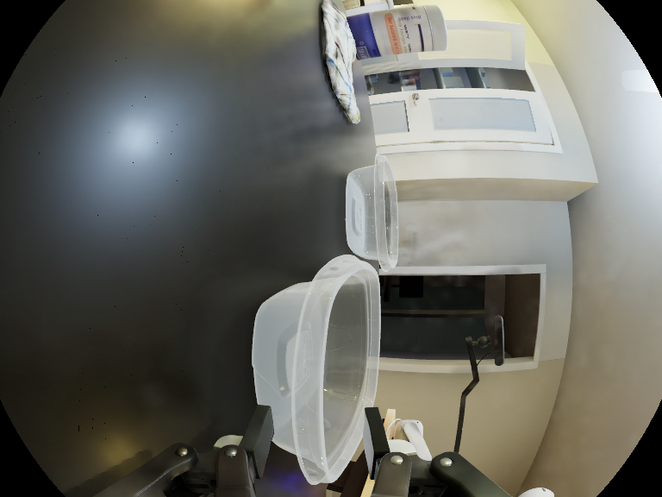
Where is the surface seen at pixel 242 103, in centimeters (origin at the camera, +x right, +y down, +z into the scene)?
(-5.9, -9.8, 14.2)

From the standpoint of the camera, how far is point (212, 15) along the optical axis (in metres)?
0.10

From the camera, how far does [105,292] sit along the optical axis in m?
0.07

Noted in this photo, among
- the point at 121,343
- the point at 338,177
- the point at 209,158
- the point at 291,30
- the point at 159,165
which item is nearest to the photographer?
the point at 121,343

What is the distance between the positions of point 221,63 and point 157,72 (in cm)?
5.2

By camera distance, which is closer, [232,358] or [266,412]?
[266,412]

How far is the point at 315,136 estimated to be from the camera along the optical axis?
256 millimetres

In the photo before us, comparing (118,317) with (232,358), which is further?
(232,358)

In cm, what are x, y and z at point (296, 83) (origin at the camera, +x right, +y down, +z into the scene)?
(-3.5, -16.4, 21.1)

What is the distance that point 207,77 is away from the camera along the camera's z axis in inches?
4.31

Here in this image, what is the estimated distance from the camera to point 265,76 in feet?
0.53

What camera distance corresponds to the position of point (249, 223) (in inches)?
6.11

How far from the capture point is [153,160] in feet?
0.29

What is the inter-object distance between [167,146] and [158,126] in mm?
11

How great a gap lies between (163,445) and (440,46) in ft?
2.10

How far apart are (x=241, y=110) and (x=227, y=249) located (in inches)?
3.66

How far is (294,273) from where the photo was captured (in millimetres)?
210
